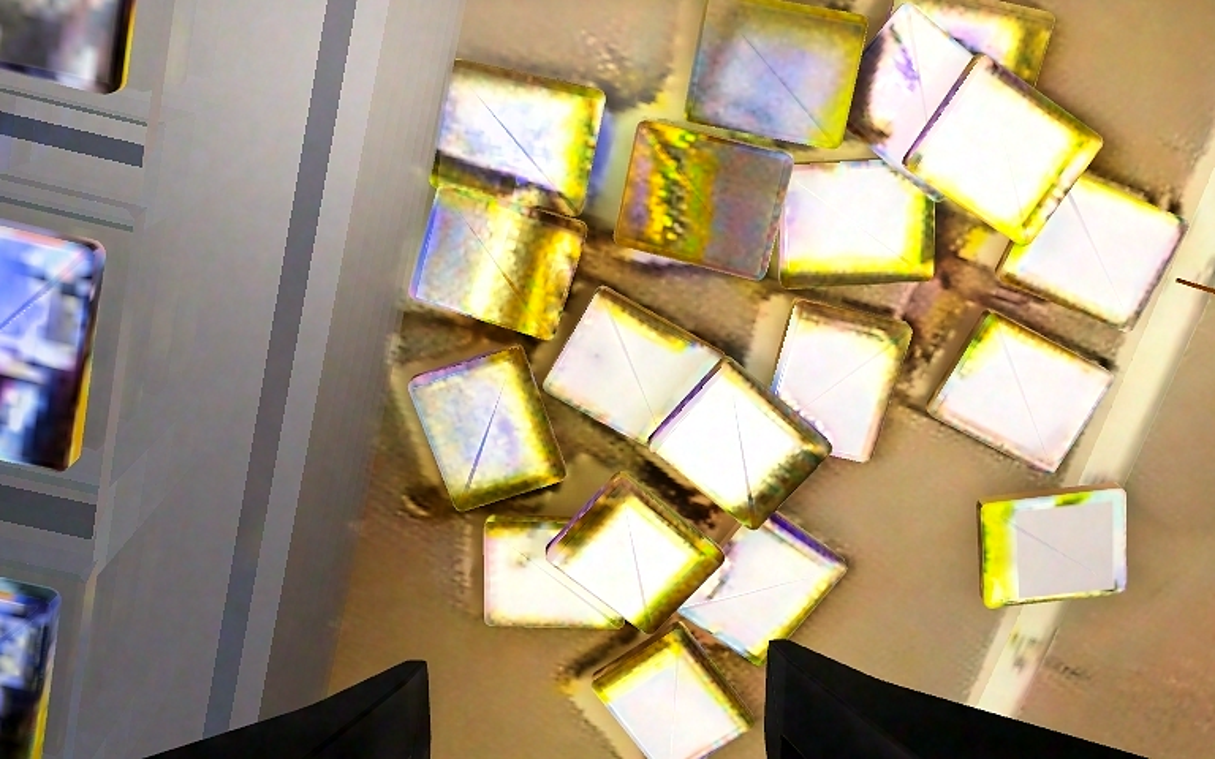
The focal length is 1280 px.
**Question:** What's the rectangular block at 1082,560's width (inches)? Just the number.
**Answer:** 1.3

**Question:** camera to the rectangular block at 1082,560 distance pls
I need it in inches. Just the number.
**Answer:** 11.3

